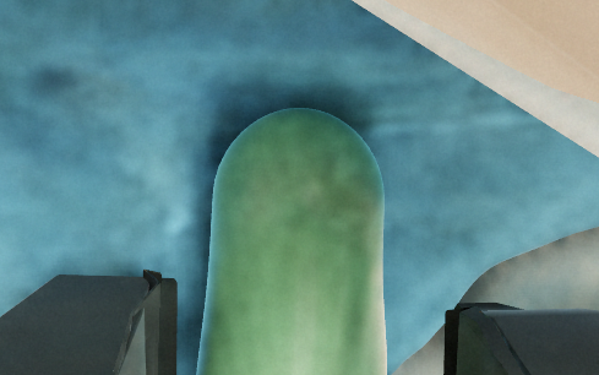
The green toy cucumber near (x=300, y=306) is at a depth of 6.5 cm.
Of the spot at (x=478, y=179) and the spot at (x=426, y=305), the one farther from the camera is the spot at (x=426, y=305).
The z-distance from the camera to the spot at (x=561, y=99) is 1.8 cm.
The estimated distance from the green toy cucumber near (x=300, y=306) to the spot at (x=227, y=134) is 2.1 cm.
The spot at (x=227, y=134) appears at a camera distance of 7.7 cm.
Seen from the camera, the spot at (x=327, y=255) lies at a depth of 6.4 cm.
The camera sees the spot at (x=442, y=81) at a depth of 6.7 cm.
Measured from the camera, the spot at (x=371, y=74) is 6.7 cm away.
